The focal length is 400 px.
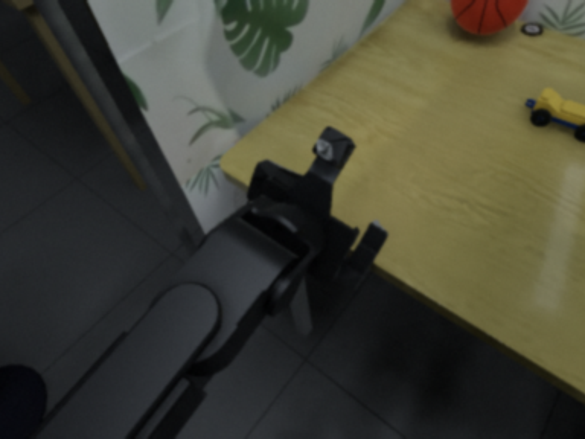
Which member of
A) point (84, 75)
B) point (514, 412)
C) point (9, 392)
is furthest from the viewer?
point (9, 392)

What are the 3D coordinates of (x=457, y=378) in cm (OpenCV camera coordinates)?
(45.9, 44.2, 108.6)

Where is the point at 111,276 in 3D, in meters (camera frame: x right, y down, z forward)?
(-0.614, 0.195, 1.388)

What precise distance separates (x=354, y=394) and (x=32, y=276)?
3.777 feet

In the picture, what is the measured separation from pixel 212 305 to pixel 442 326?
3.535 ft

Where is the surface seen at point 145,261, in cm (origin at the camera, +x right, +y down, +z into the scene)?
(-51.0, 14.6, 141.0)

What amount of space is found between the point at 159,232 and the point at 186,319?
1.295 metres

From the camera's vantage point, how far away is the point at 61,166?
172.2 cm

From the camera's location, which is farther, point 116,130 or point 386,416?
point 386,416

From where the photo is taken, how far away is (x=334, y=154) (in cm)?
32.0

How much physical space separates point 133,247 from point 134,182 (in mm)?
277

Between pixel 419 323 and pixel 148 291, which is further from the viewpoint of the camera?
pixel 148 291

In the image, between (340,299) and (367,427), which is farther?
(340,299)

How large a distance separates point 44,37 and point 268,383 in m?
1.110

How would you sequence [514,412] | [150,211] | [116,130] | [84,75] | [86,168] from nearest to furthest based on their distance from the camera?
[84,75] < [116,130] < [514,412] < [150,211] < [86,168]

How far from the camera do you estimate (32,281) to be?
140.9 centimetres

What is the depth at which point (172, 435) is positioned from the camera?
0.269 m

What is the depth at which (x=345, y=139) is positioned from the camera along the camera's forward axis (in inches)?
12.55

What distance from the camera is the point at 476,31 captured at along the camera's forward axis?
27.54 inches

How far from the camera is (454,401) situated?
105.4 centimetres

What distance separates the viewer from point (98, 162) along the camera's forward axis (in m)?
1.719

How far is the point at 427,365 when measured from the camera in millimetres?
1115

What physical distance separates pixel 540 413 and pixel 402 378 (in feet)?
1.169
